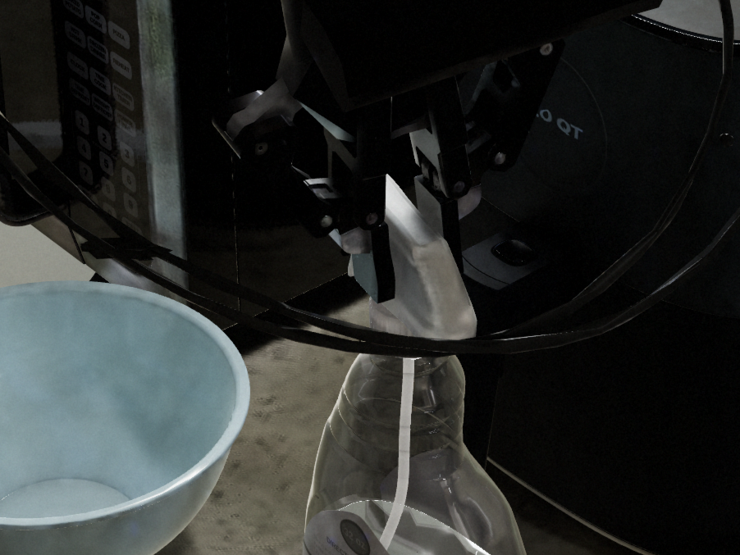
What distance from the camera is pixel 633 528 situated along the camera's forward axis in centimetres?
153.9

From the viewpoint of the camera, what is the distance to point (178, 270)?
5.410ft

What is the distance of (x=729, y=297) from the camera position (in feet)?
4.750

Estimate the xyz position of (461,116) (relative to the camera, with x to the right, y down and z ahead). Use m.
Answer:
(0.034, -0.060, 1.253)

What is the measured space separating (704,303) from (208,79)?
28.2 cm

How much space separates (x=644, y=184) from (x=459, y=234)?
0.170 meters

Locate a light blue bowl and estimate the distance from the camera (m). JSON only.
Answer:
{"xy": [73, 452], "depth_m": 1.622}

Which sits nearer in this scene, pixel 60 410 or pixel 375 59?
pixel 375 59

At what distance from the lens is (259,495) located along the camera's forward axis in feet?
5.284

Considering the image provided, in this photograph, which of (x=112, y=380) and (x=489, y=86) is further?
(x=112, y=380)

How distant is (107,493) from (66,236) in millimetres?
171

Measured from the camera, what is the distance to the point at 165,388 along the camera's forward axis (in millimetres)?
1609

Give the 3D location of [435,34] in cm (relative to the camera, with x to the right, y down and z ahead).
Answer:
(2.2, -8.1, 112.2)

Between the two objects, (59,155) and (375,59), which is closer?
(375,59)

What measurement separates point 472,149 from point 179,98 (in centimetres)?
33.8

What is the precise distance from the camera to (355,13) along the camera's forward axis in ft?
3.684

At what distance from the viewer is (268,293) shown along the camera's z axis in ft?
5.542

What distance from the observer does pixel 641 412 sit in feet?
4.930
